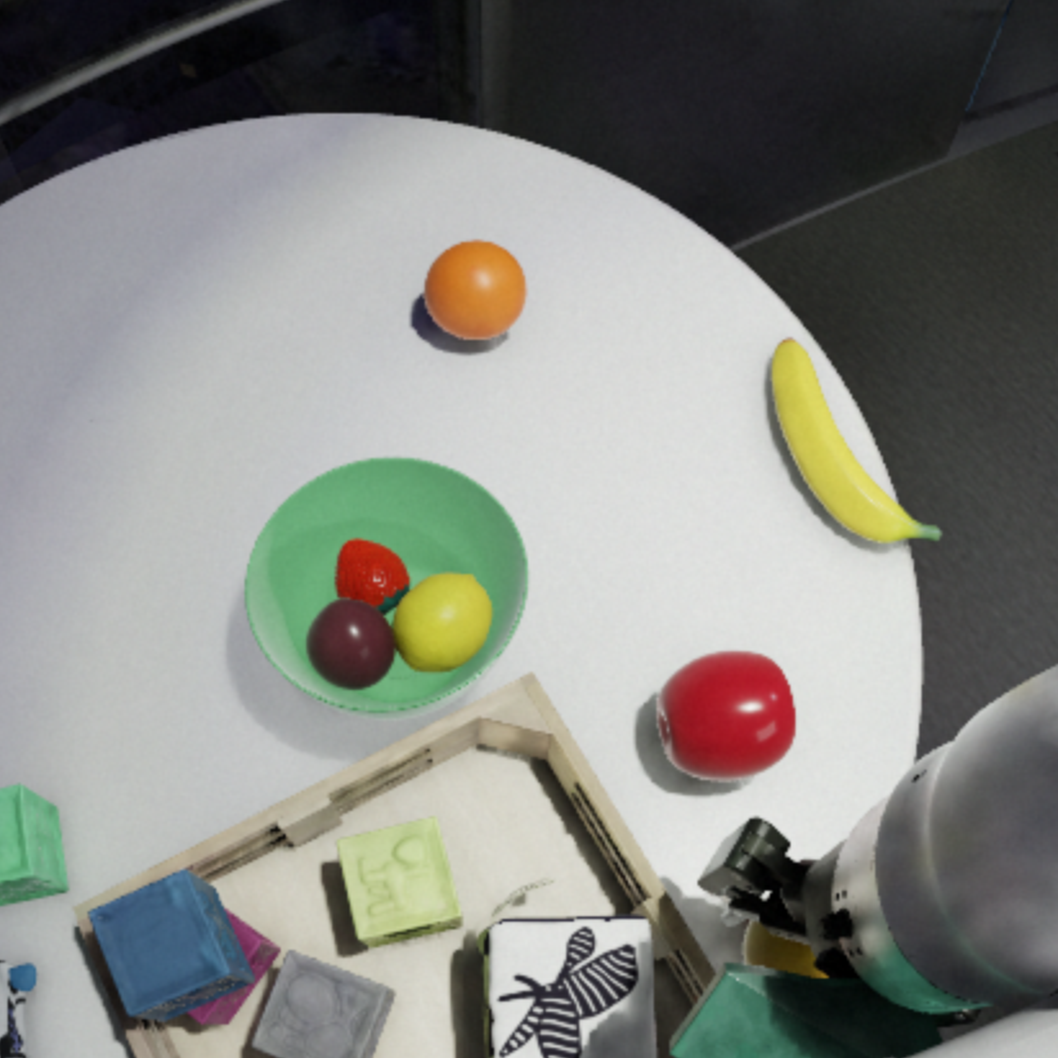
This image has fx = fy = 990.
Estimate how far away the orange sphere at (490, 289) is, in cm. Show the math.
Physical span ≈ 7.0 cm
Opposite edges: (425, 289), (527, 289)
Span in pixels = 527 - 425 = 102 px
Distance = focal length * physical span / span in pixels = 990 * 7.0 / 102 = 67.9 cm
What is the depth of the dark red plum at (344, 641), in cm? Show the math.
Physical span ≈ 5.0 cm
Opposite edges: (311, 625), (391, 664)
Span in pixels = sqrt((391 - 311)^2 + (664 - 625)^2) = 89 px
Distance = focal length * physical span / span in pixels = 990 * 5.0 / 89 = 55.6 cm
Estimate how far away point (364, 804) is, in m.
0.56
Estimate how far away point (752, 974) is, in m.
0.32
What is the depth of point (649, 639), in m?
0.60
